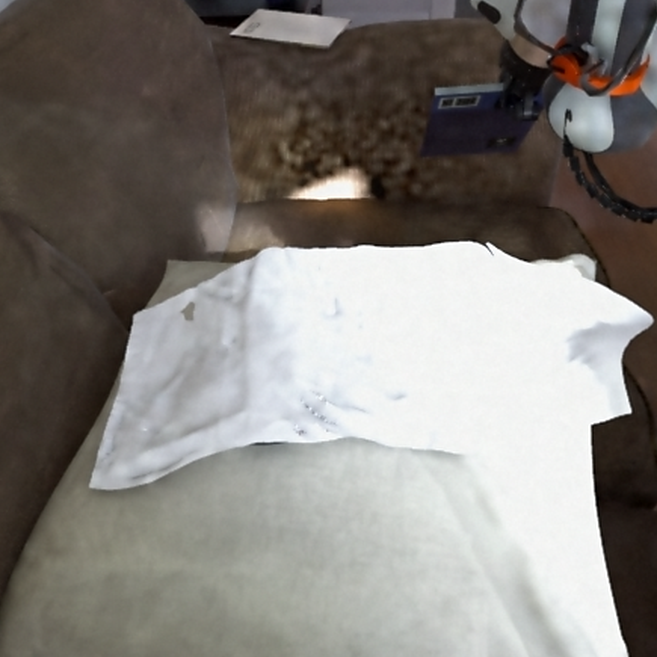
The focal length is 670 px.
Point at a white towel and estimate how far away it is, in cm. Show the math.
Location: (520, 349)
Edge pixels: (120, 376), (653, 320)
Span in the image = sqrt((653 - 120)**2 + (376 - 320)**2) = 536 px
True span ~ 40.2 cm
Distance = focal length * true span / span in the image = 670 * 40.2 / 536 = 50.3 cm
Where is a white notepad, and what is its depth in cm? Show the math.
Location: (322, 27)
Edge pixels: (241, 23), (341, 34)
Span in the image = sqrt((341 - 241)**2 + (34 - 23)**2) = 101 px
True span ~ 19.3 cm
Distance = focal length * true span / span in the image = 670 * 19.3 / 101 = 128.0 cm
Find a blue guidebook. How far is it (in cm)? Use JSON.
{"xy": [464, 123], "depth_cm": 95.8}
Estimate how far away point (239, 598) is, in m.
0.40
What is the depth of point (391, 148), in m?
1.17
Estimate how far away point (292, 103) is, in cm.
114.7
